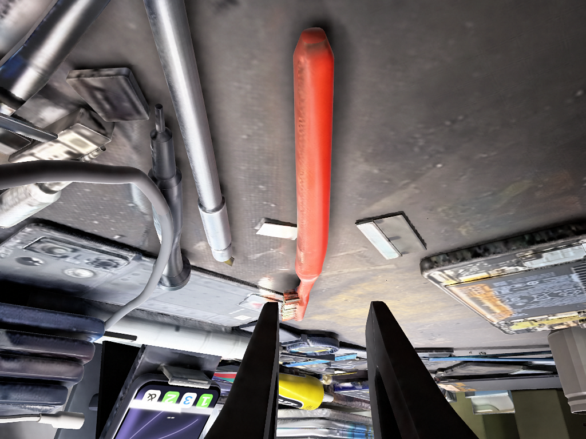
The forward distance from the fingertips along the gripper's axis to the red toothbrush is 2.9 cm.
Only counting the approach direction, the dark grey slab is forward of the fingertip plane by 3.5 cm.
Along where the gripper points, the separation between its tips and the point at (94, 33) is 3.6 cm.
